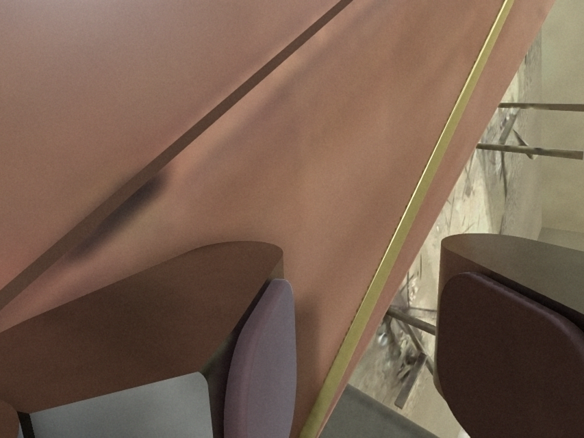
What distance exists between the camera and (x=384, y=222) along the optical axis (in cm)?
13.1

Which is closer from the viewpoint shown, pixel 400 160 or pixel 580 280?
pixel 580 280

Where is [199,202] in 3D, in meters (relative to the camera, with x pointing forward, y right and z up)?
(0.074, -0.020, 0.004)

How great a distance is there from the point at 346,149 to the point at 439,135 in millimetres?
71

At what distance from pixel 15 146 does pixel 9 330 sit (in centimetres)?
2.7

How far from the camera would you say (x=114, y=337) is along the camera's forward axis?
40 millimetres

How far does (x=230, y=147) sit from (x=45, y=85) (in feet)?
0.113

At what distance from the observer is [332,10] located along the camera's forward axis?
0.307 ft

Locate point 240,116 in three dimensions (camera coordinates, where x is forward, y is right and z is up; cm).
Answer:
(7.8, -1.2, 2.4)

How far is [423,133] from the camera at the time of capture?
14.3cm

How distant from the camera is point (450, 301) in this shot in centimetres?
6.3

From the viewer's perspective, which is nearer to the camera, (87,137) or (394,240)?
(87,137)

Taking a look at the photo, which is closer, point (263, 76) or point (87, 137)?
point (87, 137)

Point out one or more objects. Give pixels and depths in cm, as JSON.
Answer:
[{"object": "long gold strip", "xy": [329, 386], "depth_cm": 11.8}]

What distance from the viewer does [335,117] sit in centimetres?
10.1

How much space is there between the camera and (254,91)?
0.080m

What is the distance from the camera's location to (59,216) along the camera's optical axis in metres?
0.057

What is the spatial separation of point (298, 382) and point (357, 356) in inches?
1.32
